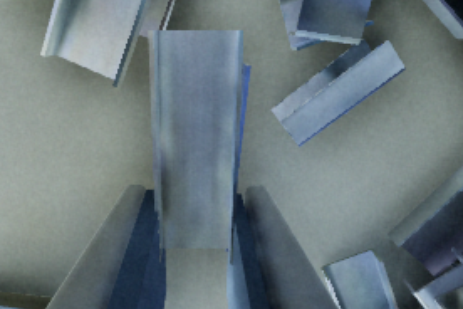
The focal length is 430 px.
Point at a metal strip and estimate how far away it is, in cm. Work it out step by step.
Location: (182, 68)
Edges: (195, 30), (195, 248)
Apparent size = 248 − 30 = 218 px
True size ≈ 3.5 cm
Depth = focal length × true size ÷ apparent size = 430 × 3.5 ÷ 218 = 6.9 cm
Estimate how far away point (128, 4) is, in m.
0.070
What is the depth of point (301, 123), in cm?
7.7
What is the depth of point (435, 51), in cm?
8.4
